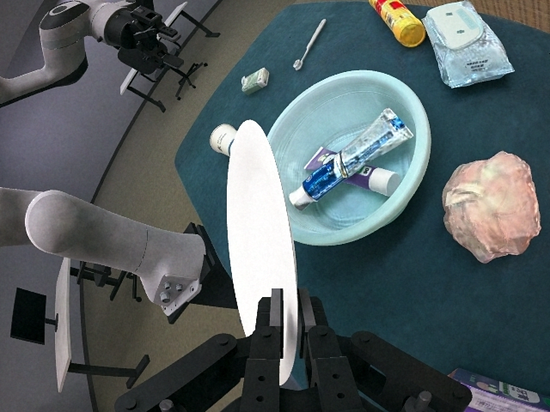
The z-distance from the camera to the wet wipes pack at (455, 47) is 12 in.
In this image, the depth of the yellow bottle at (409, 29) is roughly 15 in.
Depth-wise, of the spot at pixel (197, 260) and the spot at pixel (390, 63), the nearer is the spot at pixel (390, 63).
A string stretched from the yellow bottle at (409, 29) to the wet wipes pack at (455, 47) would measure 5 in.
